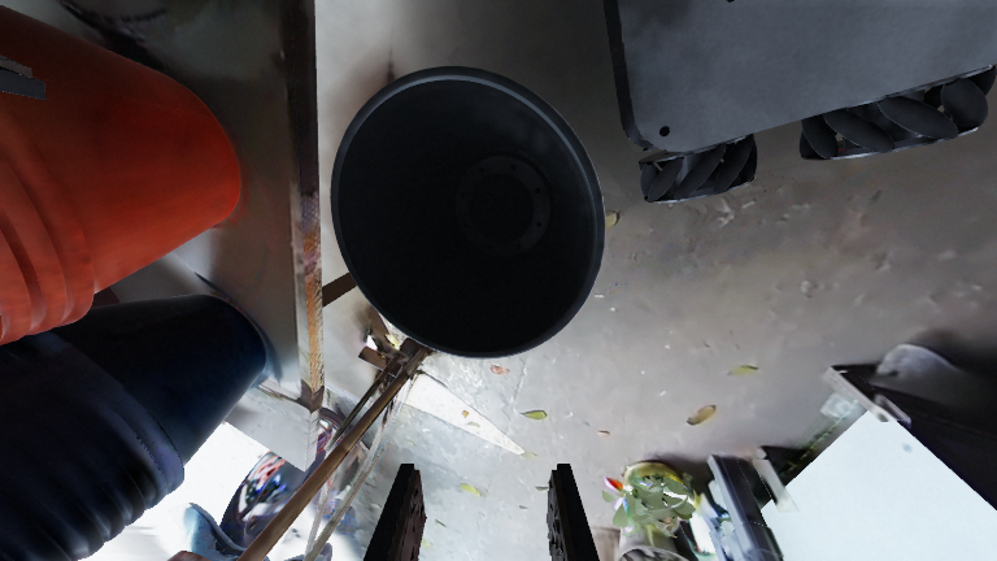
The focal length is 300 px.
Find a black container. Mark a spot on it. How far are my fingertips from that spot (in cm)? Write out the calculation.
Where the fingertips would meet: at (486, 492), depth ≈ 9.9 cm
Black container: at (429, 168), depth ≈ 41.4 cm
Ahead = object depth - fingertip depth = 41.4 - 9.9 = 31.5 cm
Right of the fingertips ≈ -9.2 cm
Down from the fingertips ≈ -22.6 cm
Straight-line distance = √(ahead² + right² + down²) = √(31.5² + (-9.2)² + (-22.6)²) = 39.8 cm
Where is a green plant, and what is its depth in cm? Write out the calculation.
Location: (666, 491)
Edge pixels: (603, 499), (694, 502)
Apparent span = √((694 - 603)² + (502 - 499)²) = 91 px
Real span ≈ 31.1 cm
Depth = focal length · real span / apparent span = 300 · 31.1 / 91 = 102.5 cm
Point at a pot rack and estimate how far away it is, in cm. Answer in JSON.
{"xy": [339, 455], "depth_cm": 69.3}
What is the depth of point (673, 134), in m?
0.394
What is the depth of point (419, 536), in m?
0.093
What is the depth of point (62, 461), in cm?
28.2
